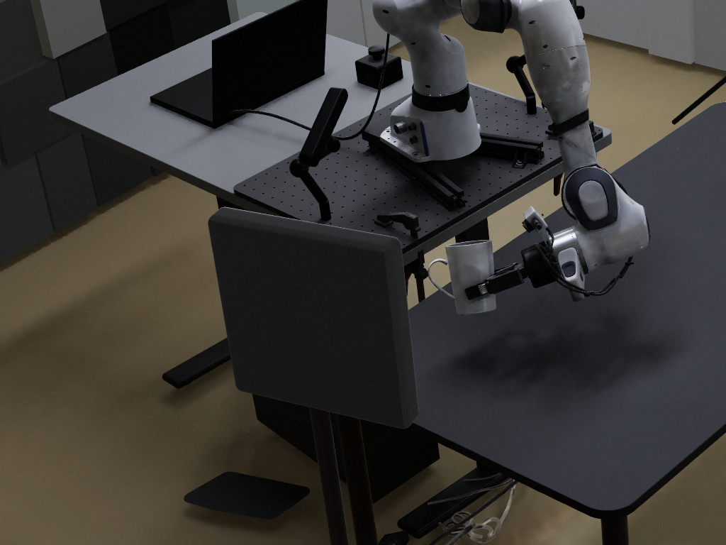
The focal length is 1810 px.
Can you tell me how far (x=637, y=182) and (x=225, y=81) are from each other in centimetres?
96.2

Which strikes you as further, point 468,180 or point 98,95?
point 98,95

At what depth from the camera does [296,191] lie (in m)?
3.796

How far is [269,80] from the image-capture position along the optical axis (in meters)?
4.172

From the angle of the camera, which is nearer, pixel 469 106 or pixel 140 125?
pixel 469 106

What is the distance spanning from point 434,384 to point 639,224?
46.1 cm

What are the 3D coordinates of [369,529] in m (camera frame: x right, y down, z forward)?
(0.013, 0.494, 3.486)

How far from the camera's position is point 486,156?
3.813m

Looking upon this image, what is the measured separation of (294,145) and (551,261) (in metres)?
1.014

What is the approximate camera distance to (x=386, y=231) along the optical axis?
141.82 inches

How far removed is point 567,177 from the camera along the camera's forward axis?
328.4 centimetres

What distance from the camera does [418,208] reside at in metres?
3.664

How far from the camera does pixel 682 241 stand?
11.633ft

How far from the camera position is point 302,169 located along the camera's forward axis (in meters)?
3.590

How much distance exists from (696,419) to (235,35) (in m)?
1.485

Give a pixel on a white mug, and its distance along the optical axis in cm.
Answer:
(462,255), 322.0 cm

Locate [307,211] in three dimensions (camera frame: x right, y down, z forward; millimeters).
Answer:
(-114, -124, 3713)

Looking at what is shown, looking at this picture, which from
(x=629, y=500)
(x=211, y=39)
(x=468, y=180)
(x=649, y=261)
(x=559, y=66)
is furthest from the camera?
(x=211, y=39)

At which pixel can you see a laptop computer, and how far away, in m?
(279, 68), 4.176 m
